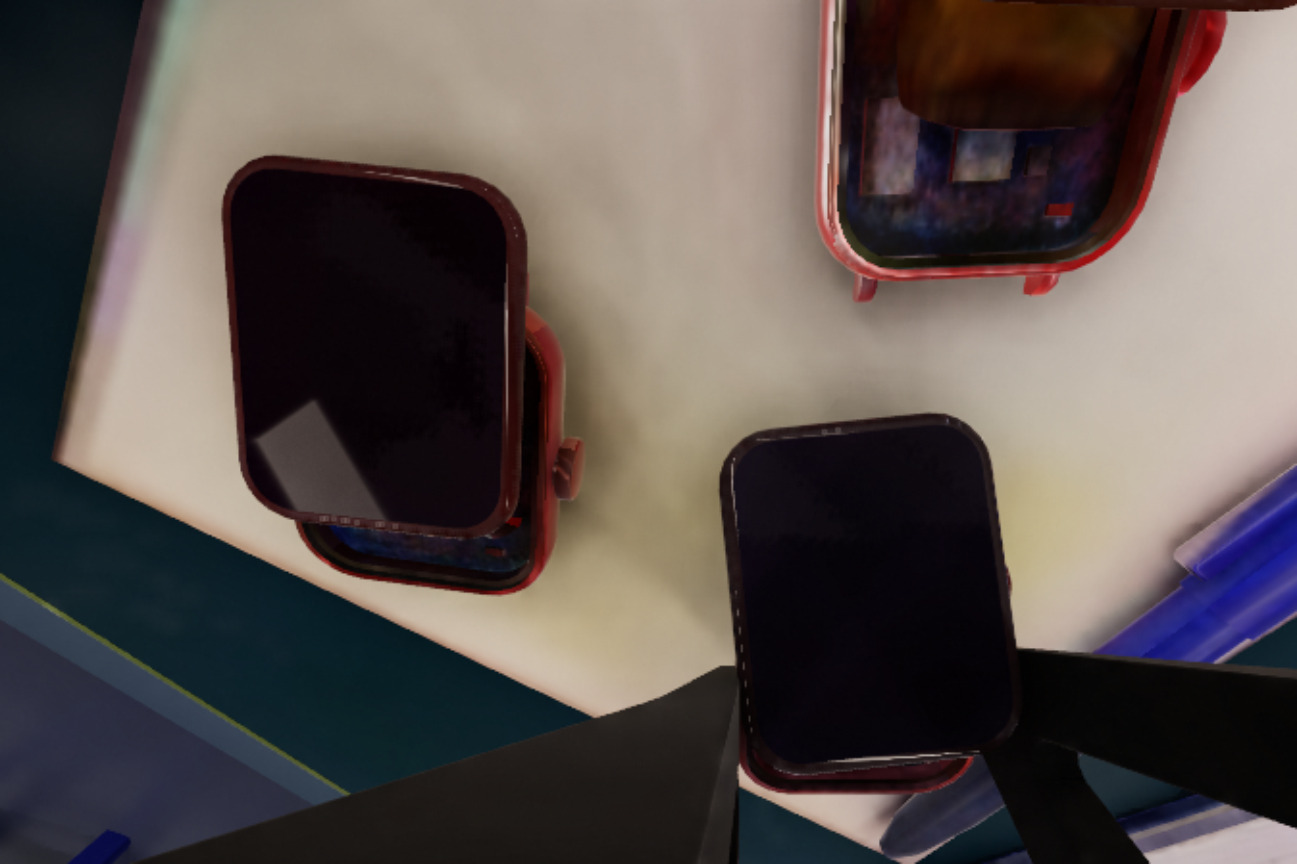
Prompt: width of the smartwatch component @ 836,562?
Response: Approx. 1.3 in

